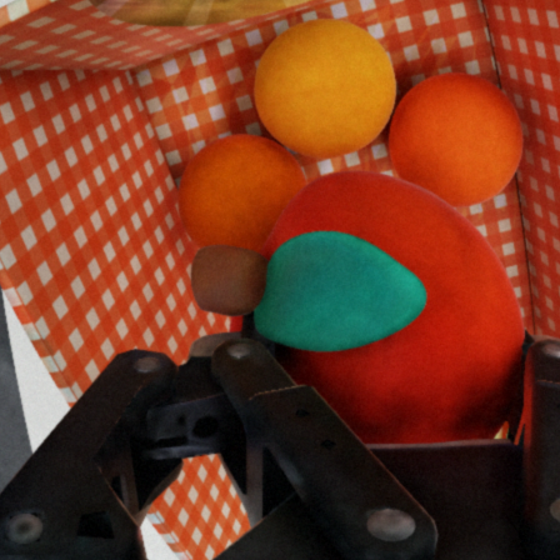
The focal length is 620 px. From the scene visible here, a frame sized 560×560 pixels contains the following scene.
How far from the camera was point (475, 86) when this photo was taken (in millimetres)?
181

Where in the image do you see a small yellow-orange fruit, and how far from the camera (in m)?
[334, 93], 0.172 m

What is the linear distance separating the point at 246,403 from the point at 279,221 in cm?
5.9

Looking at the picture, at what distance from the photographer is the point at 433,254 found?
0.126 meters

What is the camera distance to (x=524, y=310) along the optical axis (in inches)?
10.01

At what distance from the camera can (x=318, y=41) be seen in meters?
0.172

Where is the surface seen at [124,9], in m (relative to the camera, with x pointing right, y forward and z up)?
(-0.036, 0.128, 0.061)

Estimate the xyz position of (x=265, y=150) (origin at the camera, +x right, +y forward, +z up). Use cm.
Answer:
(-0.5, 19.7, 4.2)

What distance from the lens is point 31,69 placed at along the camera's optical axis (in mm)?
162

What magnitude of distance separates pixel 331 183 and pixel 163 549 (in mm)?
286

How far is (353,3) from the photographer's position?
0.656 feet

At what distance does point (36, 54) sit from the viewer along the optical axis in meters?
0.149

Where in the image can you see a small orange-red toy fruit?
[458,131]

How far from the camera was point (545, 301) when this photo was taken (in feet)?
0.790

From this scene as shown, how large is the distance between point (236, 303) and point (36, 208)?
6.4 cm
